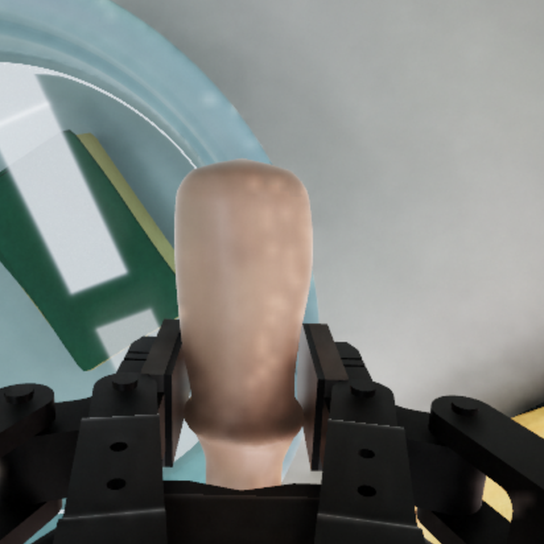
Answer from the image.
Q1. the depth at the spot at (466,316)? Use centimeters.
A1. ~31.2 cm

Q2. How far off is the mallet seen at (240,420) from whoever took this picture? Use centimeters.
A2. ~13.3 cm

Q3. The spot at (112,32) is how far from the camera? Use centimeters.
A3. ~18.3 cm

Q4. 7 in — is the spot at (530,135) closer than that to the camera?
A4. nope

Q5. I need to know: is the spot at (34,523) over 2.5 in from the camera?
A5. yep

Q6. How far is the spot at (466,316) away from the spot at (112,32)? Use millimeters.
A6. ~219 mm

